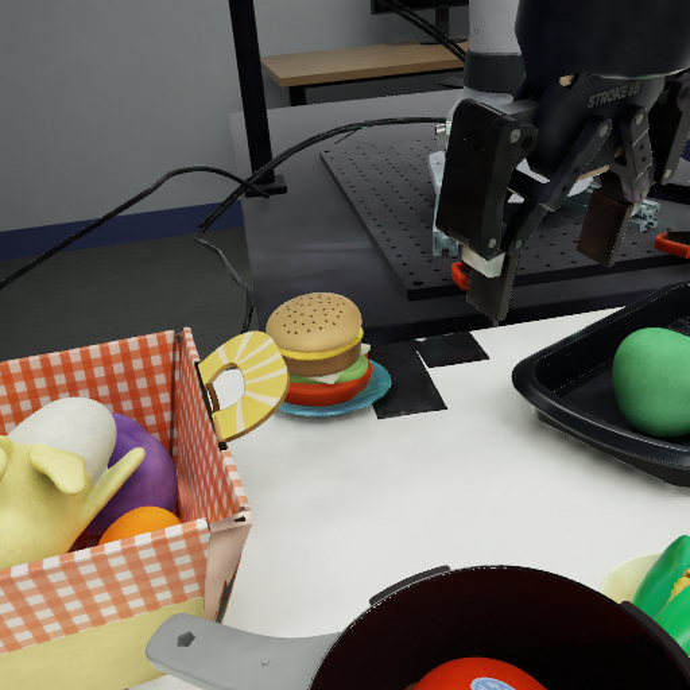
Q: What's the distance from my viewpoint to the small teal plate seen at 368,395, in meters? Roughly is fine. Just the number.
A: 0.52
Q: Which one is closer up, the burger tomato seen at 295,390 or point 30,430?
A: point 30,430
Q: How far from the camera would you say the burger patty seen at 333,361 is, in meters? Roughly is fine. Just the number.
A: 0.50
